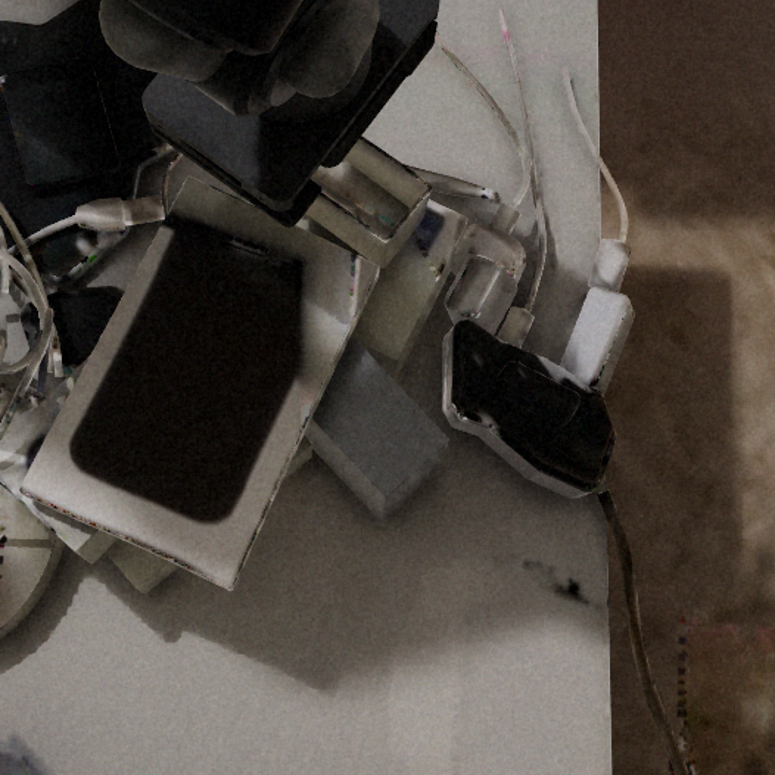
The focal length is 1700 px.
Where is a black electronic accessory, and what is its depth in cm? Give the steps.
Pixel: (579, 438)
Edges: (442, 362), (608, 461)
Span in the image = sqrt((608 - 442)^2 + (461 - 362)^2) = 193 px
Physical span ≈ 8.8 cm
Depth = focal length * physical span / span in the image = 1700 * 8.8 / 193 = 77.5 cm
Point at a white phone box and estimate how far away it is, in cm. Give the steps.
Pixel: (257, 298)
Edges: (101, 333), (306, 428)
Span in the image = sqrt((306 - 101)^2 + (428 - 333)^2) = 226 px
Physical span ≈ 9.0 cm
Depth = focal length * physical span / span in the image = 1700 * 9.0 / 226 = 67.7 cm
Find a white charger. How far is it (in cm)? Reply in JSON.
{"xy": [603, 296], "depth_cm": 77.9}
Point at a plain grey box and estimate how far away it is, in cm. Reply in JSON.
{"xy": [357, 447], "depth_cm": 70.9}
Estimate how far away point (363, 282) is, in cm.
70.3
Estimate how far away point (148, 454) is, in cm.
68.2
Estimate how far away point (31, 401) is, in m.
0.746
